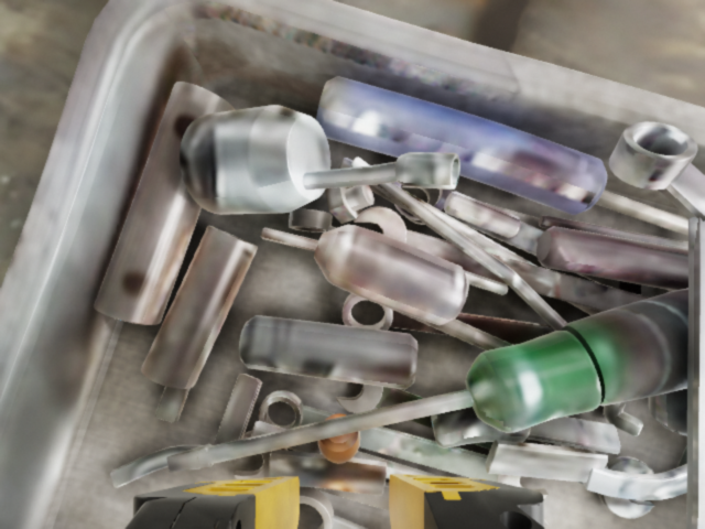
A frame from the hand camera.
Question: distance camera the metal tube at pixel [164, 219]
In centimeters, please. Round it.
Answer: 15 centimetres.

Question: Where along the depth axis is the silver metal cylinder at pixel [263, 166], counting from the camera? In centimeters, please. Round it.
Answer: Roughly 13 centimetres.

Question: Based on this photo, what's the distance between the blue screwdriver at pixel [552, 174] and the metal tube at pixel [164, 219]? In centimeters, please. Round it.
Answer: ~14 centimetres

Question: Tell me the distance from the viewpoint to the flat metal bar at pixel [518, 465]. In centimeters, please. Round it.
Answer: The depth is 16 centimetres.

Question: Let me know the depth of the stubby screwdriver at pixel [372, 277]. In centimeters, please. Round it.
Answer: 14 centimetres or so.

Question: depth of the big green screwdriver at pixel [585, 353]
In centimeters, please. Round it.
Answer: Its depth is about 13 centimetres.

